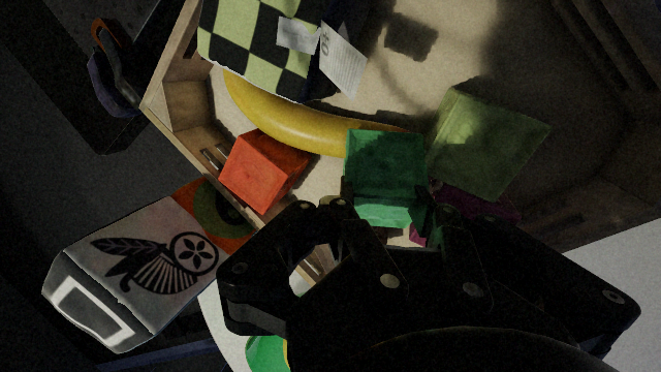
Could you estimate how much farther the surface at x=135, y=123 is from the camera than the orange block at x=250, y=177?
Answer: 6.2 in
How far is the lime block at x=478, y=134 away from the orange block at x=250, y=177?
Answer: 6.9 in
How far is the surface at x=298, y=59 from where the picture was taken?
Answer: 5.4 in
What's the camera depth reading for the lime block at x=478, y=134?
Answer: 5.9 in
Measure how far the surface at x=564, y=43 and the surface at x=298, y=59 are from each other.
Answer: 6.8 in
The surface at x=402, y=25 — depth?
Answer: 7.2 in
